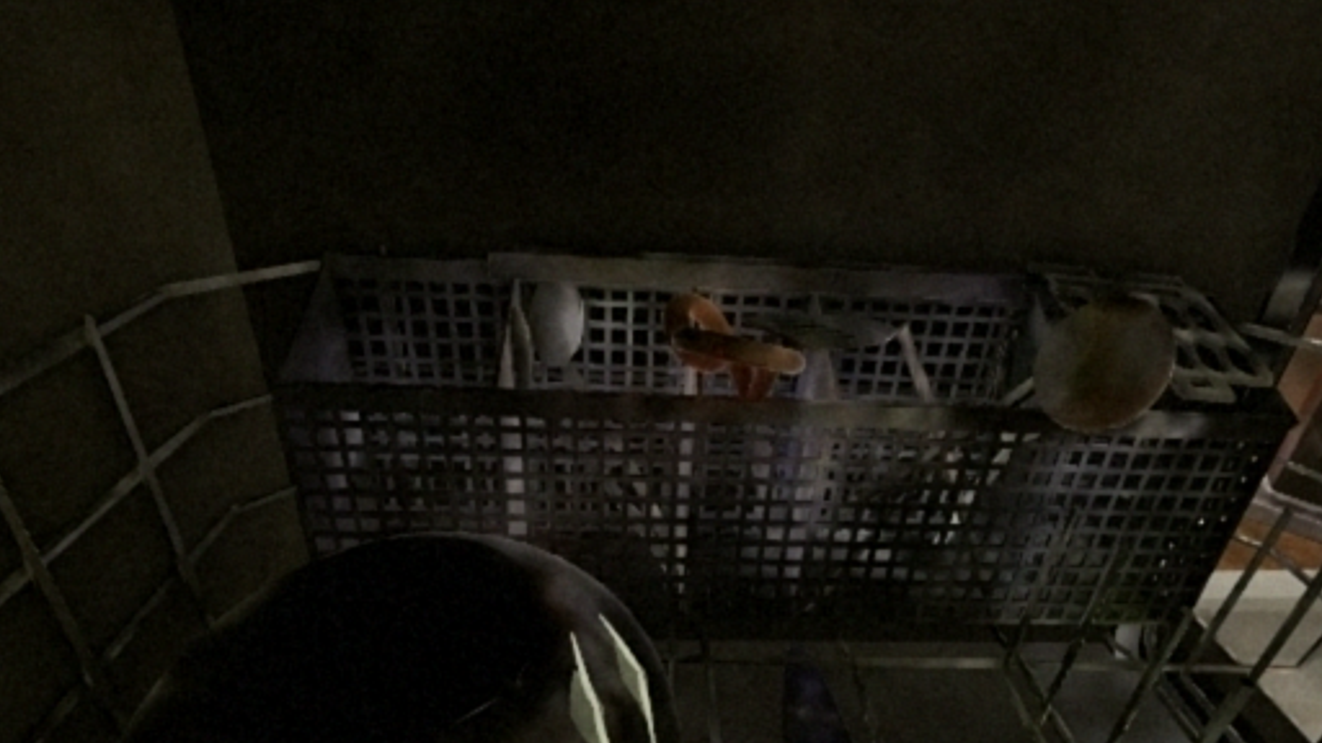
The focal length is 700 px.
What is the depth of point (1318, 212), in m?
0.371
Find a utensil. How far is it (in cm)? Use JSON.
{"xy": [822, 334], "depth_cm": 30.1}
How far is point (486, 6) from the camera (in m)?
0.311
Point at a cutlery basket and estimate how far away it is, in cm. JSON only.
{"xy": [905, 553], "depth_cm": 42.8}
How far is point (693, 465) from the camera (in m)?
0.326
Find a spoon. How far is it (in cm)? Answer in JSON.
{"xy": [551, 316], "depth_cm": 35.1}
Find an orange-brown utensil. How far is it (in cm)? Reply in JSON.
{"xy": [711, 346], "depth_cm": 25.1}
